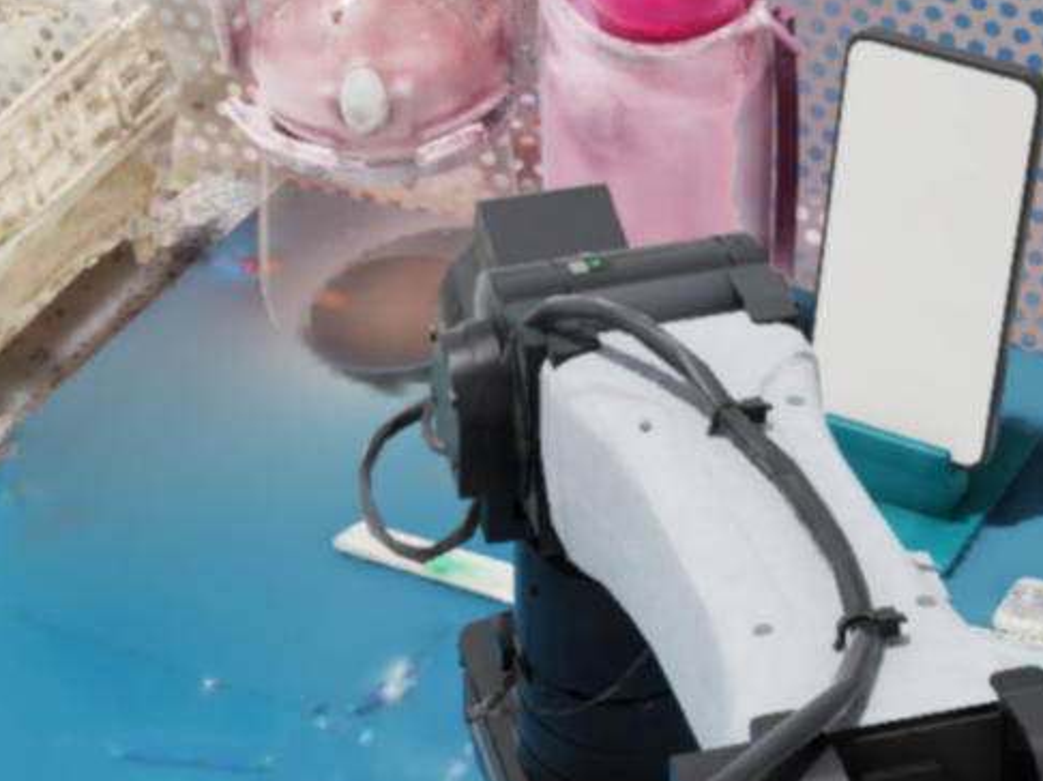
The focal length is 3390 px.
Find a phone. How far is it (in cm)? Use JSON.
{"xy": [900, 187], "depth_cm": 115.4}
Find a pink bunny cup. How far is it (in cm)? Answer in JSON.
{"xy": [357, 264], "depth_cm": 122.9}
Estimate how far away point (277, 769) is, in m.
1.11
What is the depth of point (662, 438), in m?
0.74
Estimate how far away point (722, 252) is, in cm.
81.5
